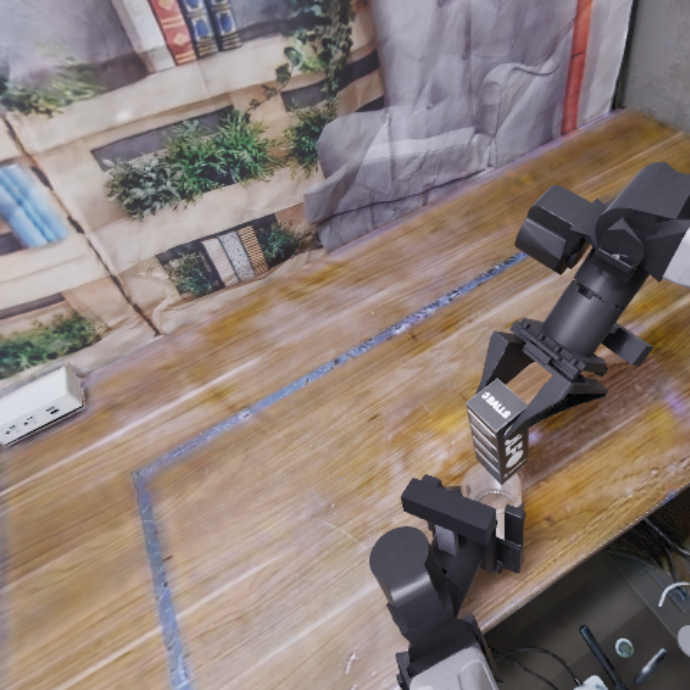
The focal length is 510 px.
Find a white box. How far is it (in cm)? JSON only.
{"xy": [23, 419], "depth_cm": 86.9}
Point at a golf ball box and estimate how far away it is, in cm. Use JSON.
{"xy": [499, 460], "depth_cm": 52.1}
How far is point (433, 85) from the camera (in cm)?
94.3
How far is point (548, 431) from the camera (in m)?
0.739
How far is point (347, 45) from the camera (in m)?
0.811
